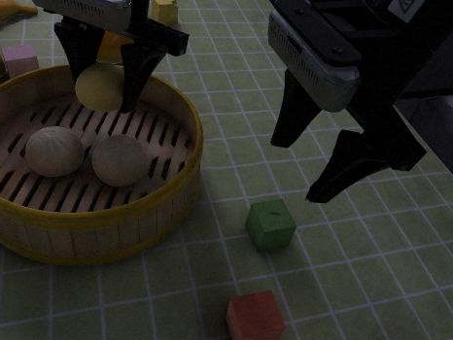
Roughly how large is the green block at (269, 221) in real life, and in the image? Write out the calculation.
True size ~ 4.7 cm
Opposite edges: (265, 201), (275, 248)
Apparent size = sqrt((275 - 265)**2 + (248 - 201)**2) = 48 px
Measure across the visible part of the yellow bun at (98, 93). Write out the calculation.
True size ~ 4.8 cm
Opposite edges: (97, 110), (101, 63)
Apparent size = sqrt((101 - 97)**2 + (110 - 63)**2) = 47 px
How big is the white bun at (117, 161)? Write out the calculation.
True size ~ 5.0 cm
Opposite edges: (100, 179), (138, 141)
Apparent size = sqrt((138 - 100)**2 + (179 - 141)**2) = 54 px
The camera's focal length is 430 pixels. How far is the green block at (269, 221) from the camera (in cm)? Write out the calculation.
Depth = focal length * true size / apparent size = 430 * 4.7 / 48 = 42.1 cm
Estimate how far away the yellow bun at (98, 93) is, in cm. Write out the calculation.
Depth = focal length * true size / apparent size = 430 * 4.8 / 47 = 43.9 cm
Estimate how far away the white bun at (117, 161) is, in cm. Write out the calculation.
Depth = focal length * true size / apparent size = 430 * 5.0 / 54 = 39.8 cm
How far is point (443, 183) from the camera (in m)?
0.528
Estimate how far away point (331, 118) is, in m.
0.585
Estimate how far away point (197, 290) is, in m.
0.378
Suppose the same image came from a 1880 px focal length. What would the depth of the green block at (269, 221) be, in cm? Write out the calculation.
Depth = focal length * true size / apparent size = 1880 * 4.7 / 48 = 184.1 cm
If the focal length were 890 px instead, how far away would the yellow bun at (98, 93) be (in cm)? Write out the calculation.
Depth = focal length * true size / apparent size = 890 * 4.8 / 47 = 90.9 cm
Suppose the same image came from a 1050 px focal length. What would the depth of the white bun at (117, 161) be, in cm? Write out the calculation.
Depth = focal length * true size / apparent size = 1050 * 5.0 / 54 = 97.2 cm
